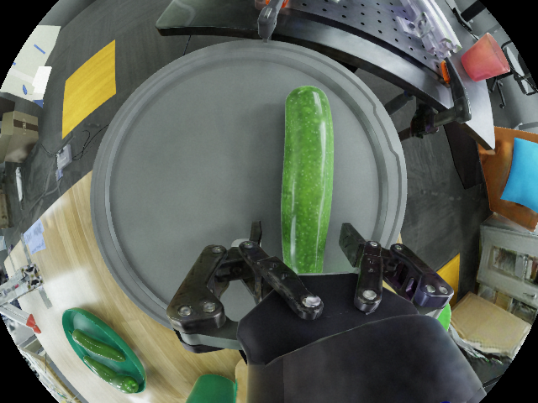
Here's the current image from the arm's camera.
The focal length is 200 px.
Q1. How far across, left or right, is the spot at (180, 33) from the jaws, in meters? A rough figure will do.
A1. left: 0.14 m

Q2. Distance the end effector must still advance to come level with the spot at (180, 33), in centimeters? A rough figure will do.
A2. around 9 cm

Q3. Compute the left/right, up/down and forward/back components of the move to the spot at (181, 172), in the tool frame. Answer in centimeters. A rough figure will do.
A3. left: 11 cm; up: 5 cm; forward: 3 cm

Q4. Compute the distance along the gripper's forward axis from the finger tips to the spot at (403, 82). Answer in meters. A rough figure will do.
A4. around 0.07 m

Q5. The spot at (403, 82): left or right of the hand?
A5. right

